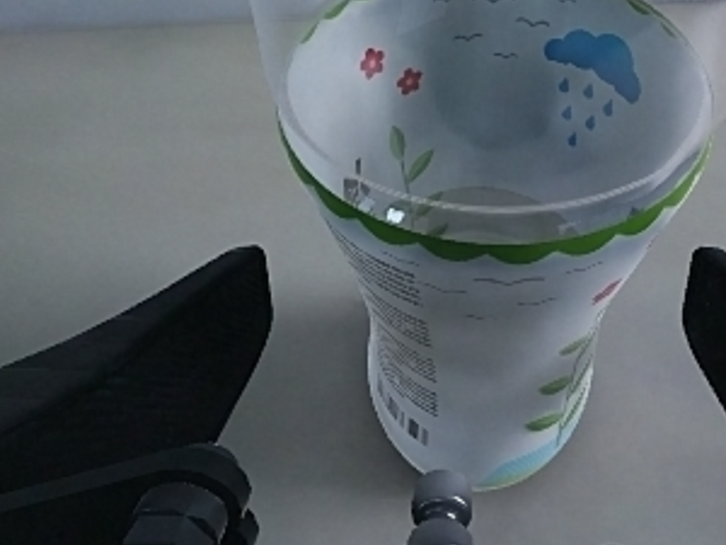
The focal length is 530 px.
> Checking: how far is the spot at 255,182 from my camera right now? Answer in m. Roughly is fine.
About 0.26 m.
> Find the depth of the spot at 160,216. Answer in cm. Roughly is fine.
About 26 cm.
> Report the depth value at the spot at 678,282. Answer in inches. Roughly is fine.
About 8 in.
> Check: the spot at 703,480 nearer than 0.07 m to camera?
No.
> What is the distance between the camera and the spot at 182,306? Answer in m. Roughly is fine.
About 0.10 m.
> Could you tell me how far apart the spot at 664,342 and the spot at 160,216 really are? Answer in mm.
About 218 mm.
